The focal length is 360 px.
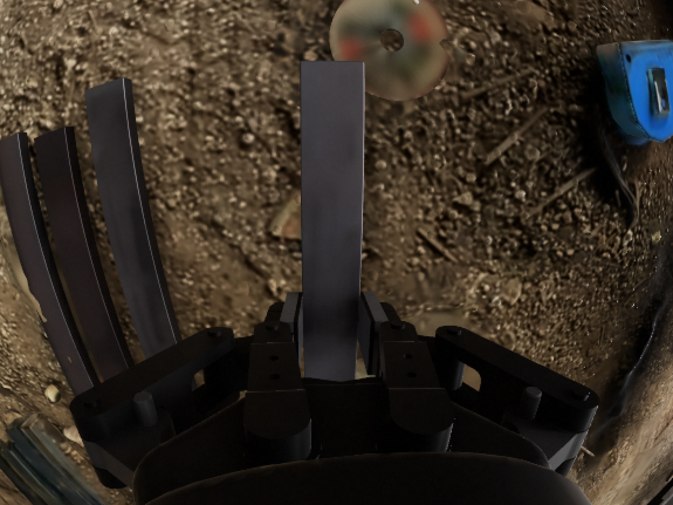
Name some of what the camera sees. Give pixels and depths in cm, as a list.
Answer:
- grey purple metal bar [337, 314]: 15.6 cm
- blue tape measure [654, 88]: 13.4 cm
- worn cutting disc [416, 59]: 15.4 cm

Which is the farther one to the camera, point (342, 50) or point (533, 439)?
point (342, 50)

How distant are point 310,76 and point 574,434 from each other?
0.142m

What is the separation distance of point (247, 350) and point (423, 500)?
0.308 ft

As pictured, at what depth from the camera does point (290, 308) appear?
13.6 centimetres

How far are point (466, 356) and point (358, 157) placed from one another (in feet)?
0.270

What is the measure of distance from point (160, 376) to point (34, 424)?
0.268 metres

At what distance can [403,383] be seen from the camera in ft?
0.246

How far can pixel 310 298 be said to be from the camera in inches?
6.01

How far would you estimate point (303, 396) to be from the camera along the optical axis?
0.216 ft

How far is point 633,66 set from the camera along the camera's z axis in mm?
133

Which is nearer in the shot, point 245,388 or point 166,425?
point 166,425

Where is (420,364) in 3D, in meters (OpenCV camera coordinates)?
(0.021, 0.027, 0.083)

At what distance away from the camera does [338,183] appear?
0.139m

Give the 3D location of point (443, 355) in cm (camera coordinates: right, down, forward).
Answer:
(3.4, 3.3, 10.9)

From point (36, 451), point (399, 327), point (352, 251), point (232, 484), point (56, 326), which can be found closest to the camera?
point (232, 484)

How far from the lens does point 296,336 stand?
0.408ft

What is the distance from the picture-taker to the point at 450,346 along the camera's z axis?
106mm
